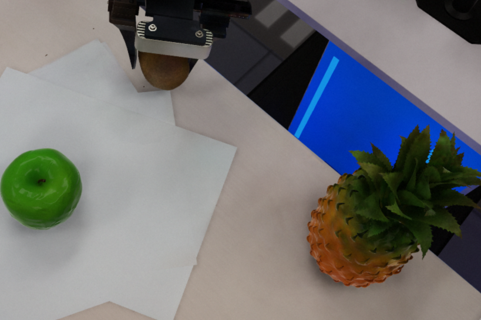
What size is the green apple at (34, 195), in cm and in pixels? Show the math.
Actual size ≈ 7.8 cm
Opposite edges: (12, 217), (70, 160)
Size in the image = √((70 − 12)² + (217 − 160)²) = 81 px
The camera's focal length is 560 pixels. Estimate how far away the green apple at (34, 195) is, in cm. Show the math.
Depth = focal length × actual size ÷ size in the image = 560 × 7.8 ÷ 81 = 53.9 cm
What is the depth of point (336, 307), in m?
0.572
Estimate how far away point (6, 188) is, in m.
0.542
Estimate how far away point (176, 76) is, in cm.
62.7
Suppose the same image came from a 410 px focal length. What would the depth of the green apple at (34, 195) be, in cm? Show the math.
Depth = focal length × actual size ÷ size in the image = 410 × 7.8 ÷ 81 = 39.5 cm
